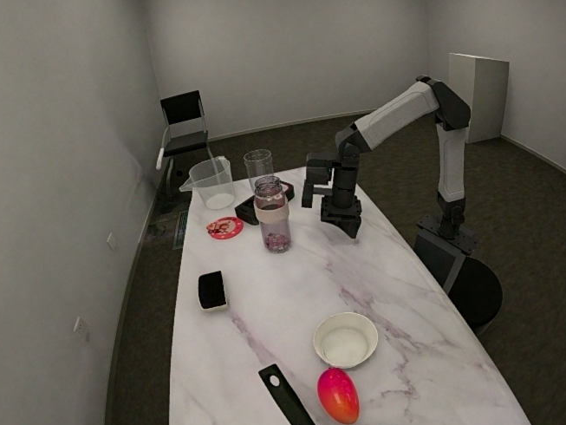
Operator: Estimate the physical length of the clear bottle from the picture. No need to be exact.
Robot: 21 cm
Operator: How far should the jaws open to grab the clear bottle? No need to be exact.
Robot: 8 cm
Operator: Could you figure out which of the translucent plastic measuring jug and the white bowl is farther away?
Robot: the translucent plastic measuring jug
